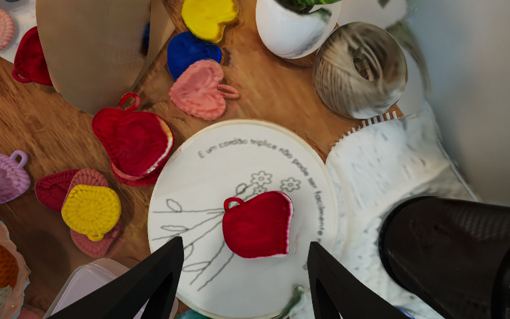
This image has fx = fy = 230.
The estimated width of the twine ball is 2.8 inches.
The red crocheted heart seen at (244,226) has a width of 2.1 inches.
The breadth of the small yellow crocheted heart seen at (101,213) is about 1.7 inches.
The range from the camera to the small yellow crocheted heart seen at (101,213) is 6.9 inches.
